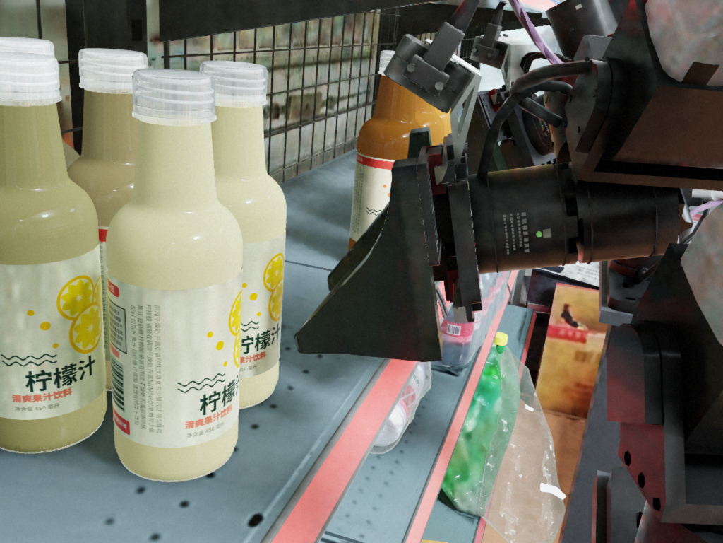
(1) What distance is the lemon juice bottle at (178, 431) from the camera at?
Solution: ~0.341 metres.
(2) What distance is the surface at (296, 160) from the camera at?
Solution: ~1.204 metres.
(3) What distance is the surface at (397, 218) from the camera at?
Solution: ~0.333 metres.
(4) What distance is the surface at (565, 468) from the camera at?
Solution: ~1.908 metres.
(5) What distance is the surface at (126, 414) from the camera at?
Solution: ~0.343 metres.
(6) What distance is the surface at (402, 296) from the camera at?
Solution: ~0.347 metres.
